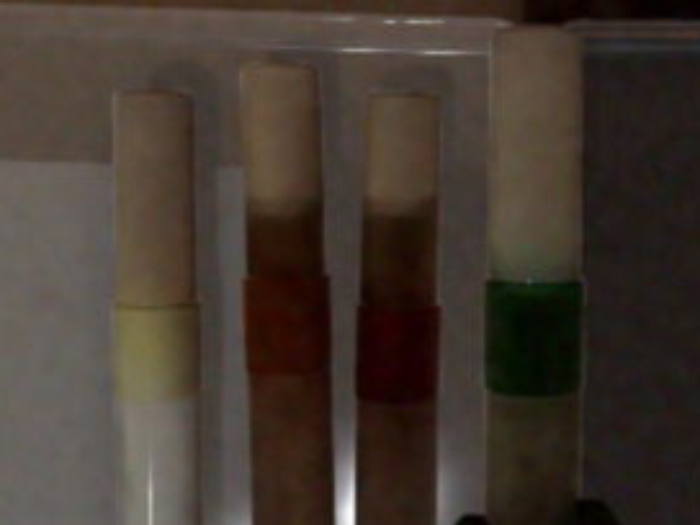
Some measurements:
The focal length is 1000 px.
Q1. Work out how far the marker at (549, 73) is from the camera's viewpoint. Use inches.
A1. 3.9 inches

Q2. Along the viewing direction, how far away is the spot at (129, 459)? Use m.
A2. 0.130 meters

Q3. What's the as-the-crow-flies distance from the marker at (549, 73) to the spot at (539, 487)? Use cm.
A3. 4.2 centimeters

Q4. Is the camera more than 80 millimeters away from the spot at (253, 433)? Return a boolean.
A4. true

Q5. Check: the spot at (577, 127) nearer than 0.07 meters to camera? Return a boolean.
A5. false

